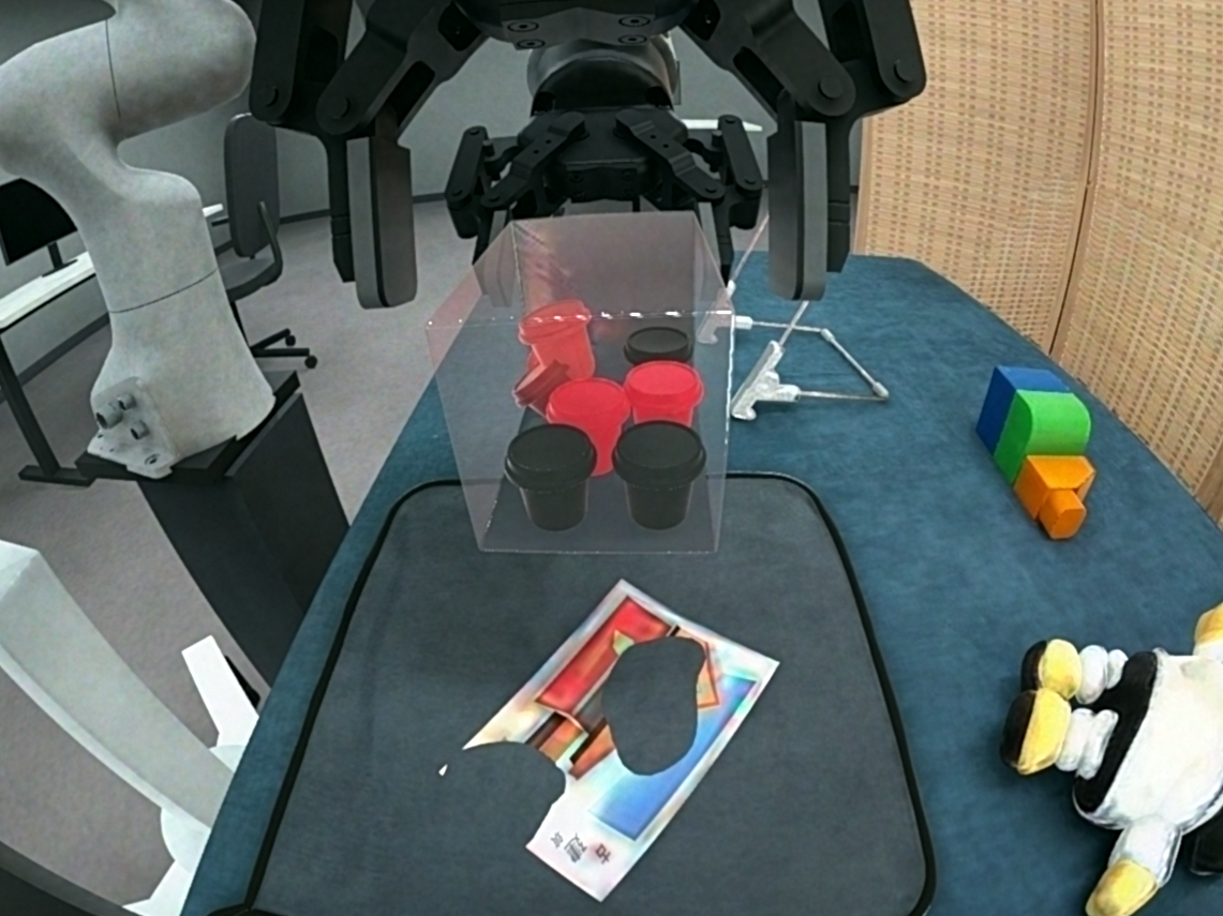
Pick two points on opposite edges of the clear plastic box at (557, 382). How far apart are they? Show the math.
Real size: about 7.4 cm
Endpoints: (437, 382), (733, 382)
Size in the image = 733 - 437 = 296 px
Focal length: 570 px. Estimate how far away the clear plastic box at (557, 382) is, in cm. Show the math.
Depth = focal length * real size / size in the image = 570 * 7.4 / 296 = 14.2 cm
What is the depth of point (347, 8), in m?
0.112
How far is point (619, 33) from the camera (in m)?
0.105
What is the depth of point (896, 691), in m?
0.227
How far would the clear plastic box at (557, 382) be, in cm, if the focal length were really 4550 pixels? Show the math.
Depth = focal length * real size / size in the image = 4550 * 7.4 / 296 = 113.8 cm
